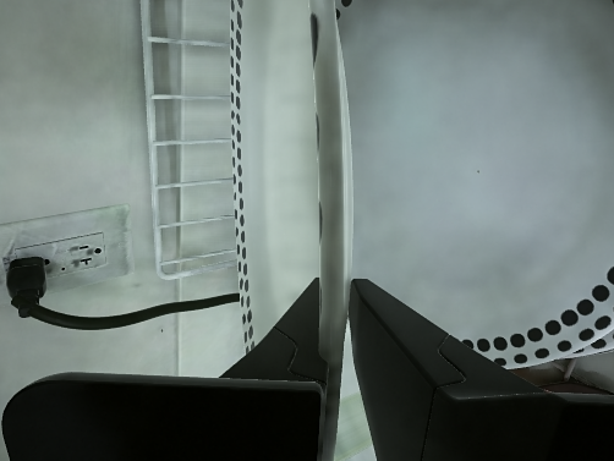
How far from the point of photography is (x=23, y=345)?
1.197 ft

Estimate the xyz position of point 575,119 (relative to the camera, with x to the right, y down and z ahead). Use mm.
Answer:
(126, -53, 213)

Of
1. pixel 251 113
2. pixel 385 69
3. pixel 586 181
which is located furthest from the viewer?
pixel 385 69

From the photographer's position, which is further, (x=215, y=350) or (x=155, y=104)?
(x=215, y=350)

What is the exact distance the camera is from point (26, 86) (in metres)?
0.278

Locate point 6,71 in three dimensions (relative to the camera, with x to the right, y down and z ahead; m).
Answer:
(-0.197, -0.104, 0.268)

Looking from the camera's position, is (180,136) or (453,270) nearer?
(453,270)

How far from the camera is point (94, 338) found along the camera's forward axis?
40.8 cm

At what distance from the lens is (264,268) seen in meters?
0.267

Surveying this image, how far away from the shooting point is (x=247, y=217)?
0.292 meters

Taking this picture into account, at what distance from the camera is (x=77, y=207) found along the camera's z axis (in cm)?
33.8

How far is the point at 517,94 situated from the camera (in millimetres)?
231

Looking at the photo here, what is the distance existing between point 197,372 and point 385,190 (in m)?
0.341

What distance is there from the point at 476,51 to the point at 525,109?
0.043 metres

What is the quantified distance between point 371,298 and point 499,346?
192mm

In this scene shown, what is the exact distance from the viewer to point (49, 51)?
278 mm

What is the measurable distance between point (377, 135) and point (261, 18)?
123 mm
